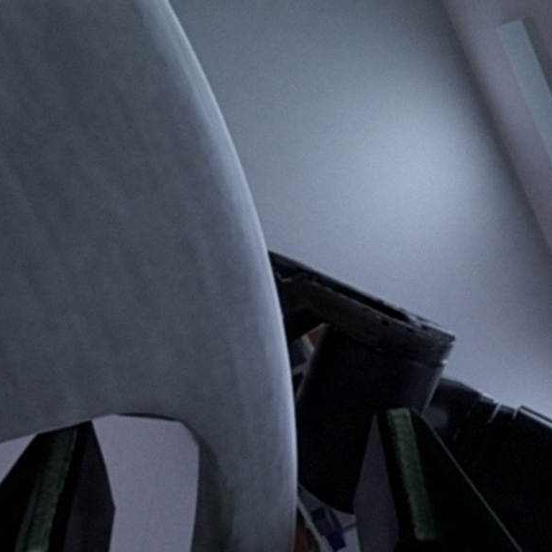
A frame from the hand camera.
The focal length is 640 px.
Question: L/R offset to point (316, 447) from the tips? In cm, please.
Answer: right 4.6

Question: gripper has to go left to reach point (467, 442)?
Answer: no

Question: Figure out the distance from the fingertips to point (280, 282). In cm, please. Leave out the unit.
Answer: 29.2

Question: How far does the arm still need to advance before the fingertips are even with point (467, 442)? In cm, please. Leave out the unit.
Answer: 16.9

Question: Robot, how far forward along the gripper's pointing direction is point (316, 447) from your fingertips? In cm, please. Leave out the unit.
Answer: 16.8

